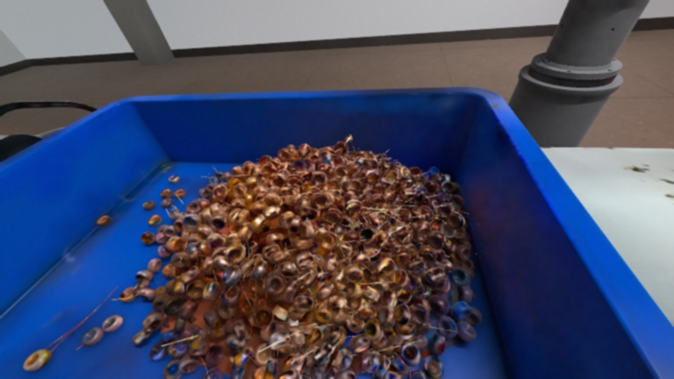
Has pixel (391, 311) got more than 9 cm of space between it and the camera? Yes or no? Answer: Yes.
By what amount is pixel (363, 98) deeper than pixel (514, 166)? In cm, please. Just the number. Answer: 8.6
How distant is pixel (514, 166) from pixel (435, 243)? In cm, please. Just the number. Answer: 7.2
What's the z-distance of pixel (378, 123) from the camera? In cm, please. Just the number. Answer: 26.2
